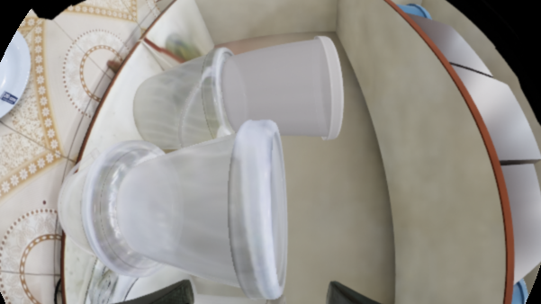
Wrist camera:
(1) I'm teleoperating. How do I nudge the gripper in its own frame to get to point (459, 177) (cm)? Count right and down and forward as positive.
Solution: +28.7, -3.7, +11.8
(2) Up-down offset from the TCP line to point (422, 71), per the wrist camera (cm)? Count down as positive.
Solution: -21.7
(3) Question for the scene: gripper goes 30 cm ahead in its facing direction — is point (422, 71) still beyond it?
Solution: no
